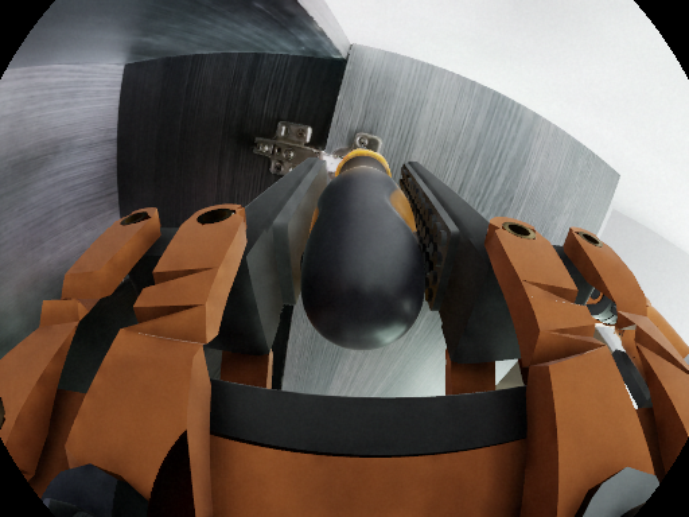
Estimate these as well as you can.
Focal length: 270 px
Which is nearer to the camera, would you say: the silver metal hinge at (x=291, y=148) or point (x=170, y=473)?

point (x=170, y=473)

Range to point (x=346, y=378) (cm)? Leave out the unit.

32.4

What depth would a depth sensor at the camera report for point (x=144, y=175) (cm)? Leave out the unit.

25.3

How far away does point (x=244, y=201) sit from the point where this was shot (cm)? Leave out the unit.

24.4

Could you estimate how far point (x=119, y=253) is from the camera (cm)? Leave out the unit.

2.9

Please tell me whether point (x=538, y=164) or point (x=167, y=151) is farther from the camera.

point (x=167, y=151)

